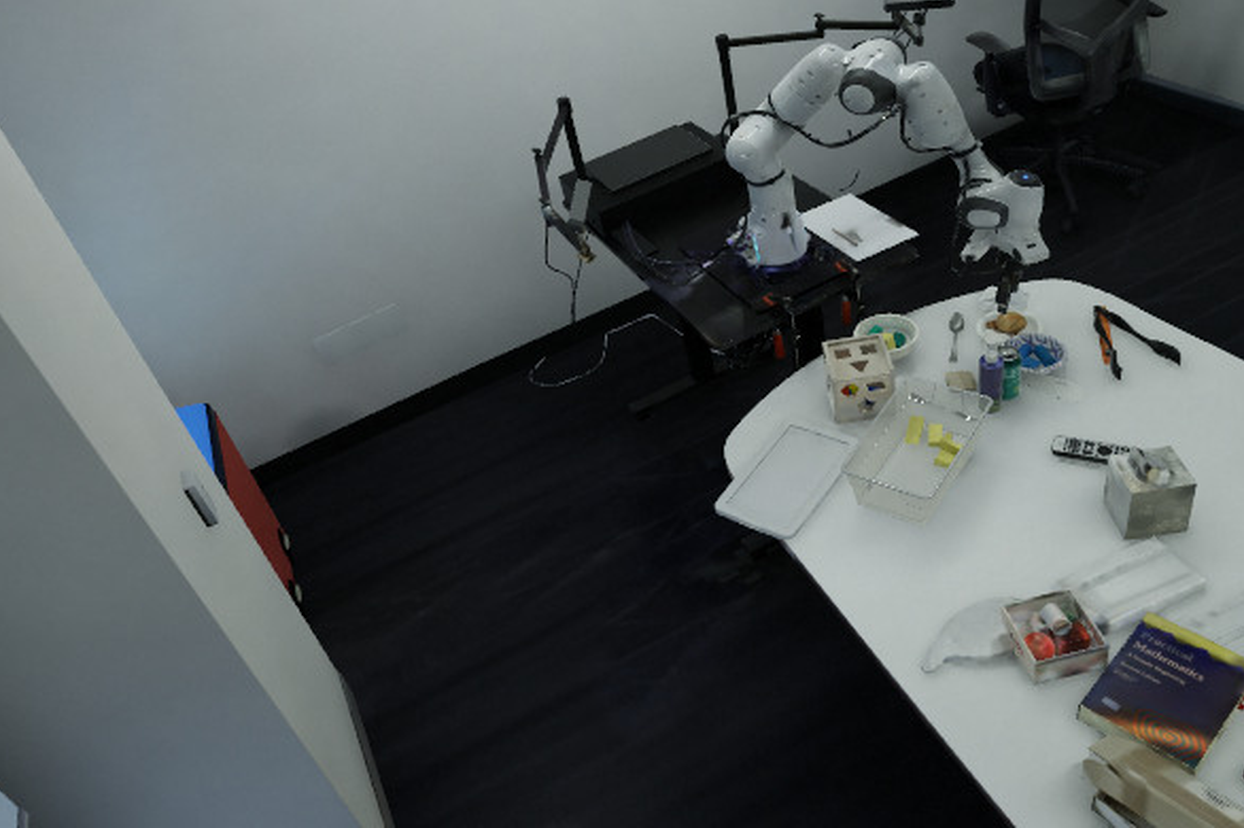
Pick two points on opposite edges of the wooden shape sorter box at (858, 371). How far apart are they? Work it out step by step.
Physical size: about 19.6 cm
Edges: (853, 337), (866, 419)
Apparent size = sqrt((866 - 853)^2 + (419 - 337)^2) = 83 px
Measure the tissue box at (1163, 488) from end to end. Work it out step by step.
Physical size: about 17.3 cm
Edges: (1104, 497), (1197, 484)
Apparent size = sqrt((1197 - 1104)^2 + (497 - 484)^2) = 94 px
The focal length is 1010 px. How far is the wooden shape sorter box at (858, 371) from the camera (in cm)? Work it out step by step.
Depth = focal length * physical size / apparent size = 1010 * 19.6 / 83 = 238.5 cm
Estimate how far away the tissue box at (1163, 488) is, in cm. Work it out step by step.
Depth = focal length * physical size / apparent size = 1010 * 17.3 / 94 = 185.9 cm
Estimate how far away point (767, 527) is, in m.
2.154
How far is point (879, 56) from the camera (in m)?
2.149
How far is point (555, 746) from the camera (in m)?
2.718
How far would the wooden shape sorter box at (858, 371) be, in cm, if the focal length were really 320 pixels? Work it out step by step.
Depth = focal length * physical size / apparent size = 320 * 19.6 / 83 = 75.6 cm
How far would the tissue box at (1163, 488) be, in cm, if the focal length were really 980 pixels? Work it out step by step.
Depth = focal length * physical size / apparent size = 980 * 17.3 / 94 = 180.4 cm
